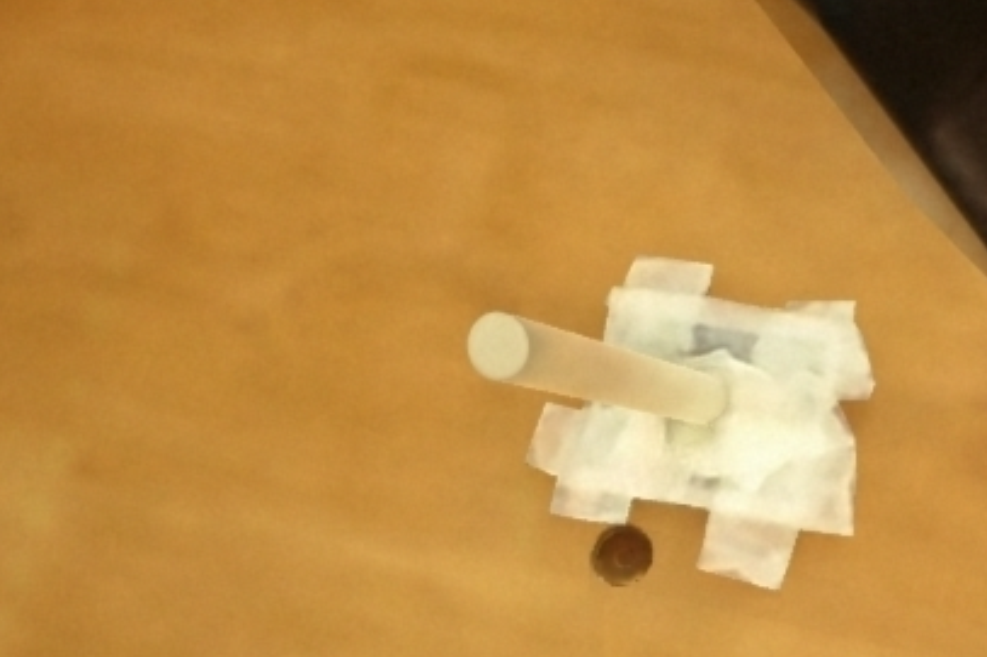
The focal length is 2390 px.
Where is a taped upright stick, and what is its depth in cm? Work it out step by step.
Pixel: (757, 464)
Opposite edges: (643, 501), (704, 264)
Span in the image = sqrt((704 - 643)^2 + (501 - 264)^2) = 245 px
True span ≈ 3.7 cm
Depth = focal length * true span / span in the image = 2390 * 3.7 / 245 = 36.1 cm
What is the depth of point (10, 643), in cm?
36.4
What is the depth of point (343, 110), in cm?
37.3
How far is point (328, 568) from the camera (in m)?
0.356
